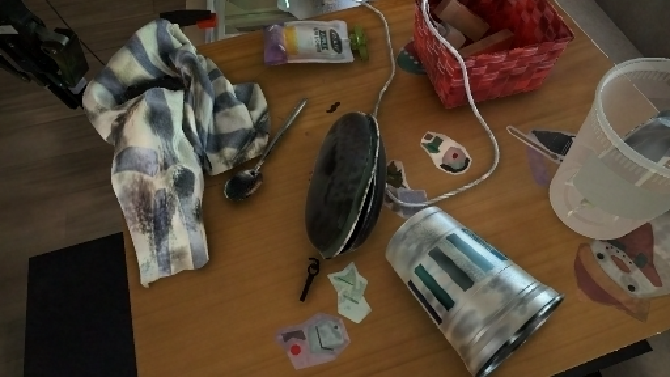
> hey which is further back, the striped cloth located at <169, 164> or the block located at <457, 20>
block
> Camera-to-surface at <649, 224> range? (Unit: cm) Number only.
43.5
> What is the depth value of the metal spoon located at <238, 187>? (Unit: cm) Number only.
46.5
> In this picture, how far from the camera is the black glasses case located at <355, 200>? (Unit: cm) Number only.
38.3
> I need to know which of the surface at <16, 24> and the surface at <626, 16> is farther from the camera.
surface at <626, 16>
